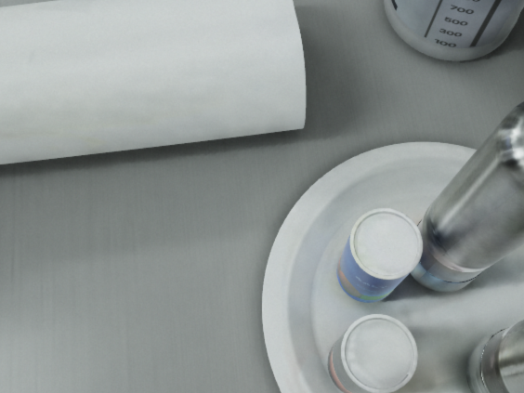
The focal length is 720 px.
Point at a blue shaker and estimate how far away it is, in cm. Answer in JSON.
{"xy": [376, 242], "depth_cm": 41.0}
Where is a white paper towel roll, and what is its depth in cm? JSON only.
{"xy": [49, 55], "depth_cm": 44.6}
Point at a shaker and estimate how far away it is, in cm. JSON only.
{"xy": [382, 351], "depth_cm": 38.6}
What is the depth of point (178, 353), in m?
0.472
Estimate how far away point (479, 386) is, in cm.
43.9
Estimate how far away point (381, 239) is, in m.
0.410
